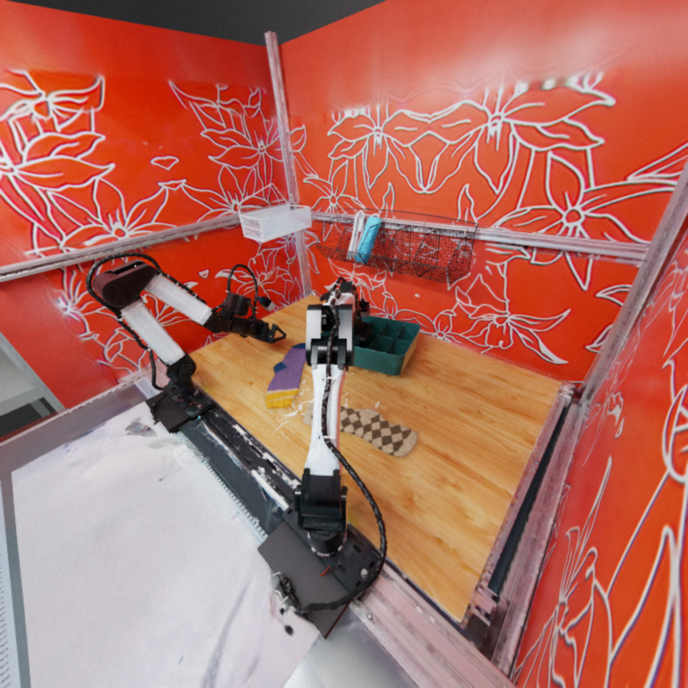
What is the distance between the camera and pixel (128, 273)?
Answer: about 65.4 cm
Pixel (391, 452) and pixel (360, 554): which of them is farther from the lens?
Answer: pixel (391, 452)
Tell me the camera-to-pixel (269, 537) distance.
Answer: about 56.2 cm
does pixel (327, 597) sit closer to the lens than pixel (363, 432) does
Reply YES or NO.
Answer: YES
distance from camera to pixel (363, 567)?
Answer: about 50.5 cm
